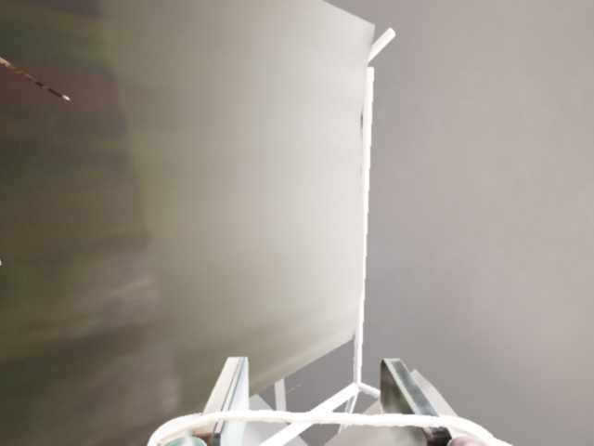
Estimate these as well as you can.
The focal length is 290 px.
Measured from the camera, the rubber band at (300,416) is 7 cm away.
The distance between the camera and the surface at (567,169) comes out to 127 cm.
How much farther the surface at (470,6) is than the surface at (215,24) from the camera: 89 cm.
